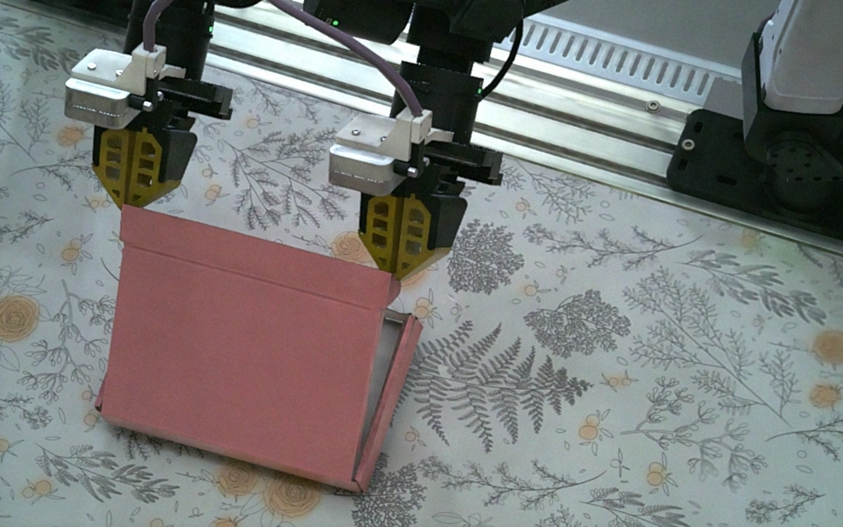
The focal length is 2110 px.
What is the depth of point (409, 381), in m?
1.522
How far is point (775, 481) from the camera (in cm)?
145.9
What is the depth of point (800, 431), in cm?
147.6
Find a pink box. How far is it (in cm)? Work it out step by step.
Position in the image: (295, 333)
Endpoints: (114, 314), (401, 389)
Span in the image = √((401 - 114)² + (389 - 314)²) = 297 px
Actual span ≈ 20.8 cm
Distance = focal length · actual span / span in the image = 2110 · 20.8 / 297 = 147.8 cm
